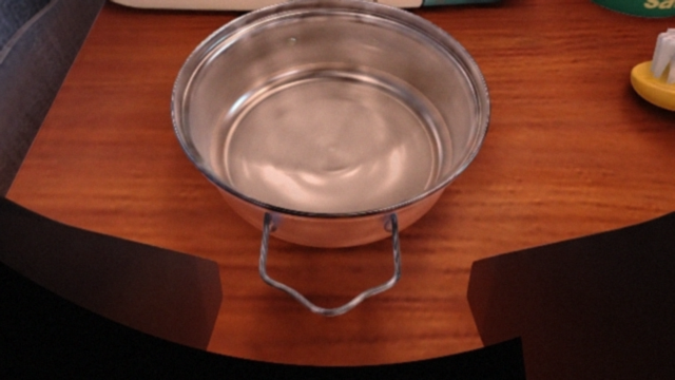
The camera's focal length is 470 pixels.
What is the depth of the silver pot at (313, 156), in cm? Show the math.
Real size ≈ 9.6 cm
Edges: (190, 53), (433, 205)
Apparent size = √((433 − 190)² + (205 − 53)²) = 287 px
Depth = focal length × real size ÷ apparent size = 470 × 9.6 ÷ 287 = 15.7 cm
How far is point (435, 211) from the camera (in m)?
0.159
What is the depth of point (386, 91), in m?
0.191
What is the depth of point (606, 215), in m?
0.158
